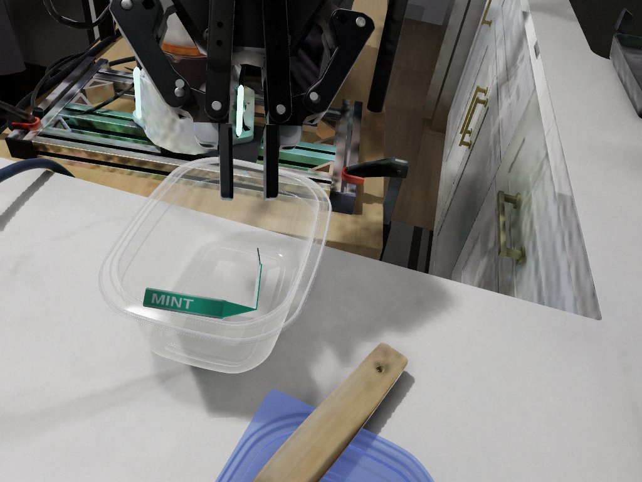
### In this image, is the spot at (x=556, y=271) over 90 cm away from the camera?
no

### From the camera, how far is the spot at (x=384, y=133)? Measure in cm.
approx. 91.3 cm

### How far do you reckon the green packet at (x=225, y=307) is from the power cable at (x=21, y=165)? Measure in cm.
approx. 25.7 cm

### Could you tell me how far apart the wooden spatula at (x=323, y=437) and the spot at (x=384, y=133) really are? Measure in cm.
approx. 71.9 cm

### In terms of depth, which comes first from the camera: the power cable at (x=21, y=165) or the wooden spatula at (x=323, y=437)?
the wooden spatula

